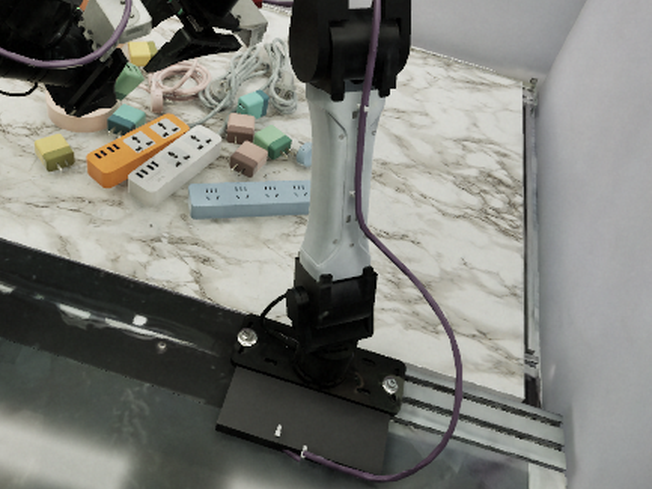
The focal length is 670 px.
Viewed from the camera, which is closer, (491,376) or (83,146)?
(491,376)

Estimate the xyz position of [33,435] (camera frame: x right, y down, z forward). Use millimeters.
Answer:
(-300, 197, 680)

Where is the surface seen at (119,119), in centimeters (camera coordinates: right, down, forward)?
(-30.7, -18.6, 97.5)

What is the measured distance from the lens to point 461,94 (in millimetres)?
1250

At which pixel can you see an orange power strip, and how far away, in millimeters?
[140,142], 947 millimeters

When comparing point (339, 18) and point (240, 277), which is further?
point (240, 277)

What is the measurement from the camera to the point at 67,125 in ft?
3.17

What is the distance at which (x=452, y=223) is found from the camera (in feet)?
3.34

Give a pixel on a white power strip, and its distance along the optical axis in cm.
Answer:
(185, 163), 93.9 cm

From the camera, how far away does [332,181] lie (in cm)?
62.5

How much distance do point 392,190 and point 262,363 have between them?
391mm

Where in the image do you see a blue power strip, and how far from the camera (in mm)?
[205,205], 899 mm

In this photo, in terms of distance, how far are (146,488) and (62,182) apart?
0.45 metres

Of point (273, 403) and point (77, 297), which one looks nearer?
point (273, 403)

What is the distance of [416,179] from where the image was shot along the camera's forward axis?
106.6 cm

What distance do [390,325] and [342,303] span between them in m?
0.20

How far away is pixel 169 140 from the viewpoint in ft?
3.16

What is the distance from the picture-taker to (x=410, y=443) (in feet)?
2.52

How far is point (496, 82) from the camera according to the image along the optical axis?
1300 millimetres

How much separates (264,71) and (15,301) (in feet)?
1.94
